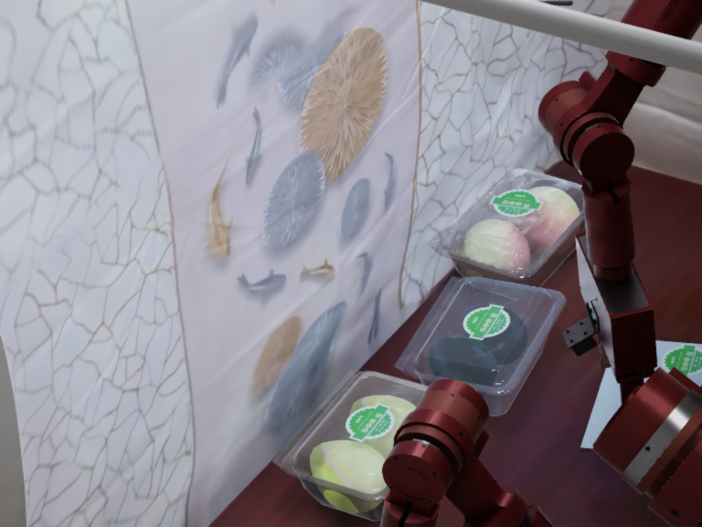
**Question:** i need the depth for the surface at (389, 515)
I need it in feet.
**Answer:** 7.7 ft

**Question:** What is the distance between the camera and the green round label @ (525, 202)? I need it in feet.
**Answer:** 10.3 ft

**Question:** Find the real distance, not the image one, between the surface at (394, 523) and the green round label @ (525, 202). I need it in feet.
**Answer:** 2.7 ft

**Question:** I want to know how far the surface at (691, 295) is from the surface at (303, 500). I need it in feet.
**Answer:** 1.7 ft

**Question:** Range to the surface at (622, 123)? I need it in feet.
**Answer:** 8.8 ft

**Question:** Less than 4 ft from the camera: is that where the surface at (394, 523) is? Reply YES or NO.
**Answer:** NO

